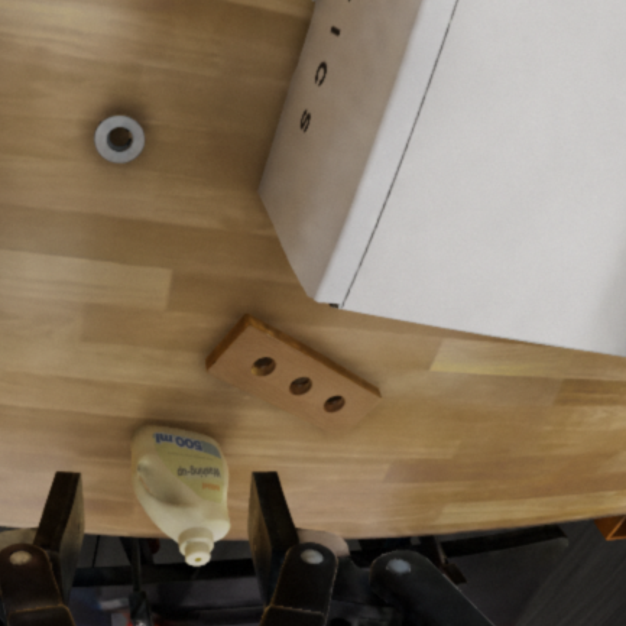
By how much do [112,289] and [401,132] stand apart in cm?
19.5

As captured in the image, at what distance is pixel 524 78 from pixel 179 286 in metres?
0.214

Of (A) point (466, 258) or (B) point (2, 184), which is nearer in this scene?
(A) point (466, 258)

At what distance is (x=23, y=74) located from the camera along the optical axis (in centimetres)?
27.4

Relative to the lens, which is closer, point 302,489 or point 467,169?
point 467,169

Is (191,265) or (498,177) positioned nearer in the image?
(498,177)

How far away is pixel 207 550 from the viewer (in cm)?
35.1

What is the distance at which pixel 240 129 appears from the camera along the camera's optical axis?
32.1 centimetres

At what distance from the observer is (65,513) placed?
0.490 feet

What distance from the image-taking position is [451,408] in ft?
1.567

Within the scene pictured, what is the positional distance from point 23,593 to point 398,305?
7.16 inches

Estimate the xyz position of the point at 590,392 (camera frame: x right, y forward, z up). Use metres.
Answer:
(0.230, 0.520, -0.066)

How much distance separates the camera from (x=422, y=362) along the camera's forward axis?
1.455 feet

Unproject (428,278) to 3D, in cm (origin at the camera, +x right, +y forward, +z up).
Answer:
(4.5, 26.0, 1.3)

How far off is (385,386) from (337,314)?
0.243ft

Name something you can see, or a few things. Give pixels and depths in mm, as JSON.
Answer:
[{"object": "brown wooden block", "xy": [297, 356], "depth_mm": 395}, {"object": "cream yellow bottle", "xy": [178, 499], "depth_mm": 370}]

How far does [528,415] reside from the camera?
1.674 feet

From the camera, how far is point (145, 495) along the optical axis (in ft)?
1.192
